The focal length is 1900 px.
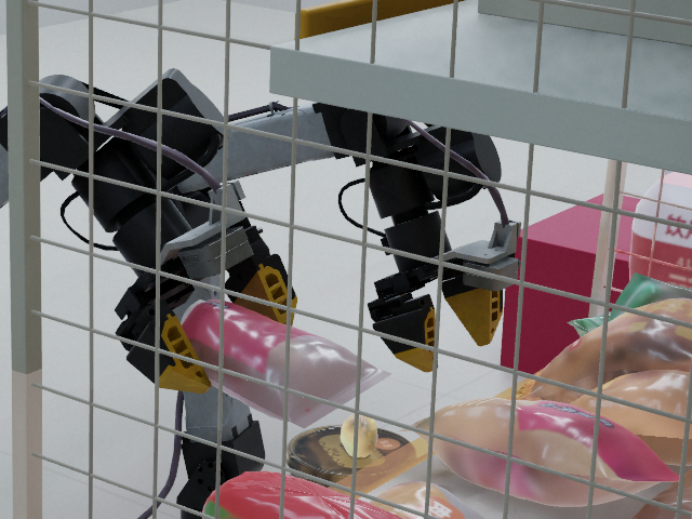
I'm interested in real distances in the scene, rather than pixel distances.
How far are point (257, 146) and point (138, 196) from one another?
416mm

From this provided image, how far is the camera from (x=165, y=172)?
4.853 feet

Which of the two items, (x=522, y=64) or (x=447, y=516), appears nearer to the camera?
(x=522, y=64)

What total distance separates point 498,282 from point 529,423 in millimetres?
340

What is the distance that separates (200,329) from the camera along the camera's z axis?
1.462 meters

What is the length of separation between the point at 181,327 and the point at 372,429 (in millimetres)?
791

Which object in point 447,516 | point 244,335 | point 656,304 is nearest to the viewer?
point 447,516

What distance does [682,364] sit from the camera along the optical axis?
1.561 m

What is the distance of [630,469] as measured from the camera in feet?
4.727

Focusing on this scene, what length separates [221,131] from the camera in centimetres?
147.6

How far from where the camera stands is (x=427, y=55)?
1045mm

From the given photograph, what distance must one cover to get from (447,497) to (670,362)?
0.948ft

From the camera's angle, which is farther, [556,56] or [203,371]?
[203,371]

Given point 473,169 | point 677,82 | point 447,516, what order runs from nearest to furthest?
1. point 677,82
2. point 447,516
3. point 473,169

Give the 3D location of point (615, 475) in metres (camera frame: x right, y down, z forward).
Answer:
(0.202, 0.162, 1.425)

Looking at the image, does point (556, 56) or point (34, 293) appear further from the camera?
point (34, 293)

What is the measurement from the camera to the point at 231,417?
6.527 feet

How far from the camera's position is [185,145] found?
4.822 ft

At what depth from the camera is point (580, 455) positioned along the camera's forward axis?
1.432 m

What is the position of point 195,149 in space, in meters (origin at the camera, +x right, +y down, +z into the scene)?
(-0.117, -0.085, 1.474)

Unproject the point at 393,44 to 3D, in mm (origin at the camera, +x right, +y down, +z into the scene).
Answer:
(27, -121, 1071)

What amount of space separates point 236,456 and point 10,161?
0.846 metres

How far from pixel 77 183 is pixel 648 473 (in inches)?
19.62
